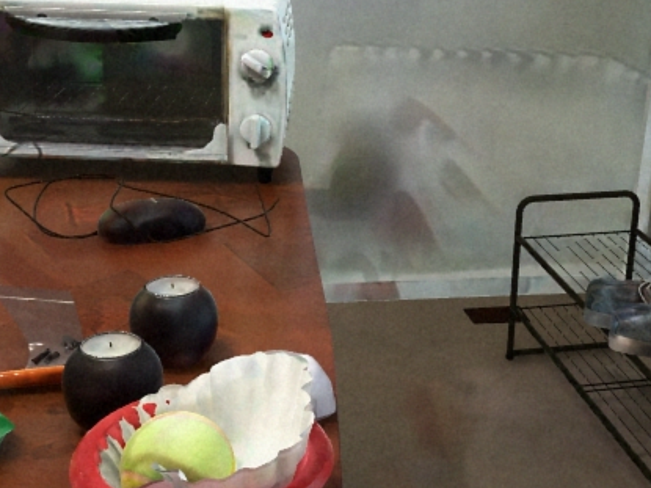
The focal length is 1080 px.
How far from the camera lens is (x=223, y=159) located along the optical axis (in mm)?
1213

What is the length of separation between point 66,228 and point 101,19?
231 mm

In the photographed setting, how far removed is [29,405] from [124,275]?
23.8 centimetres

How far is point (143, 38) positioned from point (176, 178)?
182mm

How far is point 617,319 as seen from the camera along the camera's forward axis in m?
1.847

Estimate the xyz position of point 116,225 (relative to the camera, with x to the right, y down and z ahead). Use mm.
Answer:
(-201, -18, 1051)

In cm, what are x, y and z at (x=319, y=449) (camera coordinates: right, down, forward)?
(-0.4, 11.9, 62.8)

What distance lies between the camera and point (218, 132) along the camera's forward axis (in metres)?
1.206

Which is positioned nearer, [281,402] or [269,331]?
[281,402]

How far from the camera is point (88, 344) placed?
73.2cm

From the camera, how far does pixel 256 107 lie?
47.25 inches

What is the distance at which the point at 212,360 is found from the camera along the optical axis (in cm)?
83.6

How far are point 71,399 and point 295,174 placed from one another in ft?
1.992

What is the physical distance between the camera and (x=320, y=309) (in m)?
0.925

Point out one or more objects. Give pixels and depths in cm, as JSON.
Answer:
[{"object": "white toaster oven", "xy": [11, 83], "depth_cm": 119.6}]

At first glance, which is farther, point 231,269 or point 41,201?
point 41,201

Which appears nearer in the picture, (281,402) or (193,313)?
(281,402)

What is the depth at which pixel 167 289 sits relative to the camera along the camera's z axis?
81.8cm
